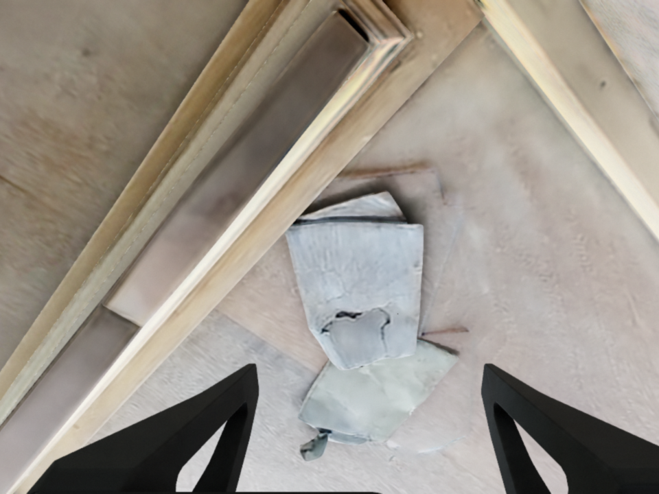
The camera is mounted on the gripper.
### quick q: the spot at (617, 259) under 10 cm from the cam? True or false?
false

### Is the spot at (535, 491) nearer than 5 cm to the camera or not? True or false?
false

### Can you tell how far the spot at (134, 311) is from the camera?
15.2 cm

